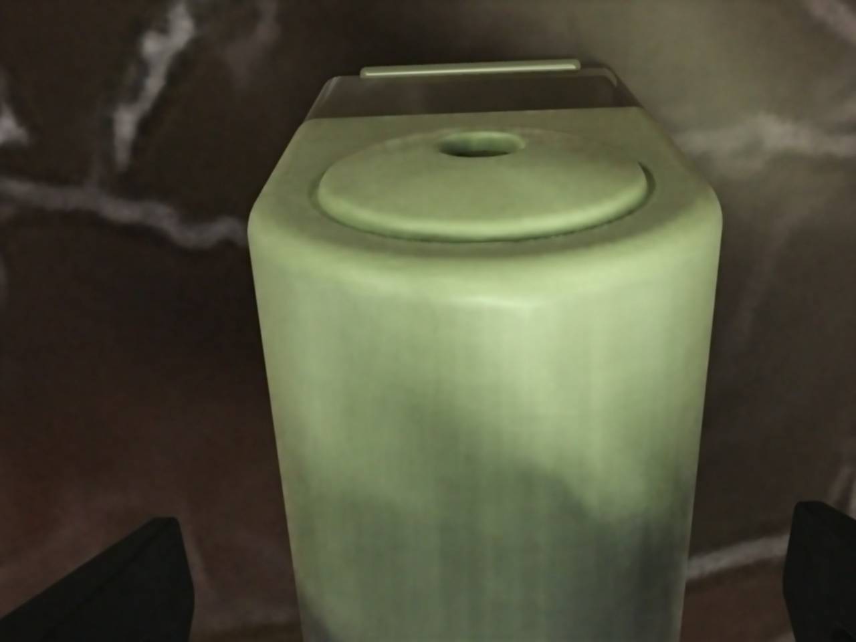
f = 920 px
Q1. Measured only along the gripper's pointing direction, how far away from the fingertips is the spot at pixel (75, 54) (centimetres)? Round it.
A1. 6 cm

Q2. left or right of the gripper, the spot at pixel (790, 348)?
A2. Right

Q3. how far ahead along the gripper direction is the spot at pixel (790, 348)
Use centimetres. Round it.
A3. 6 cm

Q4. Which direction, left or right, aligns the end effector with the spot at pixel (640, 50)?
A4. Right

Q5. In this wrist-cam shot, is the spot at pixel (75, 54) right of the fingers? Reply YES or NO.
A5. NO

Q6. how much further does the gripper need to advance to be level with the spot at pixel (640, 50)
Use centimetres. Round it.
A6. 6 cm

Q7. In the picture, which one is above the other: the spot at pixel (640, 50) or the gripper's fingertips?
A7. The spot at pixel (640, 50)

